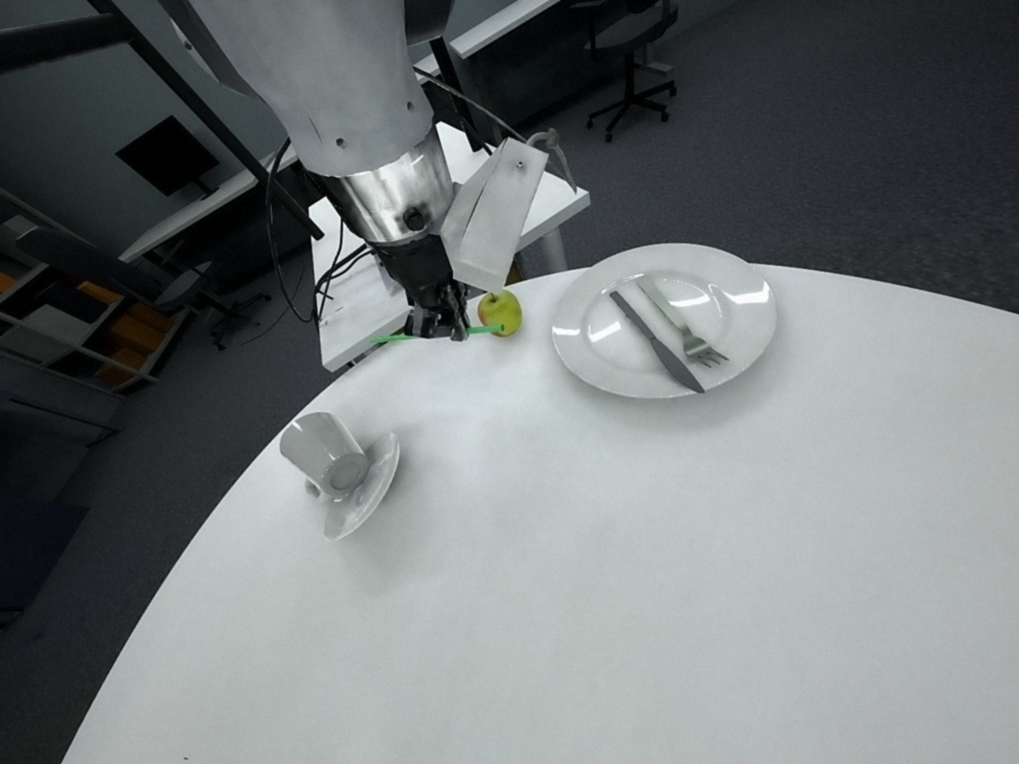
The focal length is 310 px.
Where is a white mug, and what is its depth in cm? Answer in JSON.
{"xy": [341, 465], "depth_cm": 39.1}
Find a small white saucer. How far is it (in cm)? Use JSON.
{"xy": [384, 453], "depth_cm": 43.7}
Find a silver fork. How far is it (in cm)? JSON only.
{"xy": [693, 346], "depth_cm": 36.0}
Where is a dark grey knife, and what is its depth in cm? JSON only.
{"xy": [680, 368], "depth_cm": 33.6}
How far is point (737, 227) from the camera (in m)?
1.39
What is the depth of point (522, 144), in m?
0.24
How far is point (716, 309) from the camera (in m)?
0.38
